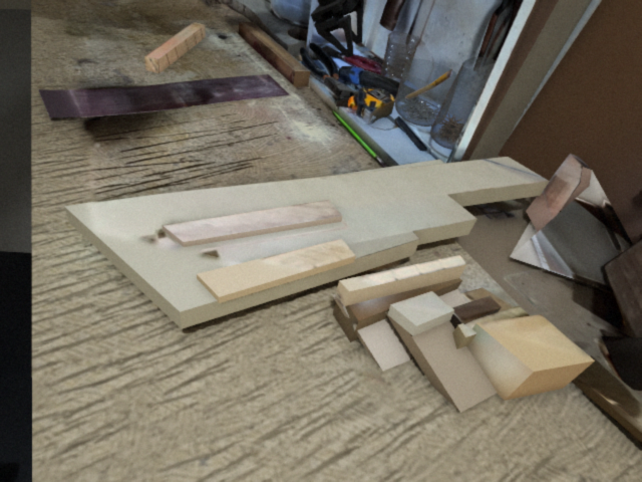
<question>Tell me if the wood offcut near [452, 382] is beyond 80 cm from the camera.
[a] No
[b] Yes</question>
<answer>a</answer>
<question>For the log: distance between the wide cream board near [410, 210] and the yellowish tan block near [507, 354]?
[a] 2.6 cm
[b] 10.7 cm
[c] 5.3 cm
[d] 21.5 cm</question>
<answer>d</answer>
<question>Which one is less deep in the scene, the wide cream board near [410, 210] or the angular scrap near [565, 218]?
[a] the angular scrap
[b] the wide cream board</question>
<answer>b</answer>
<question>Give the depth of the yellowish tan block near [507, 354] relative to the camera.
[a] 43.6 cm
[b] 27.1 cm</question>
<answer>a</answer>
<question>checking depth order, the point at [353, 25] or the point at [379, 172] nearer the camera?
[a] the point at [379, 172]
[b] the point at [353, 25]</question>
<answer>a</answer>
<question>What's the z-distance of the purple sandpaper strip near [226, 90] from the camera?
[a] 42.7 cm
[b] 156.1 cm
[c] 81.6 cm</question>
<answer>c</answer>
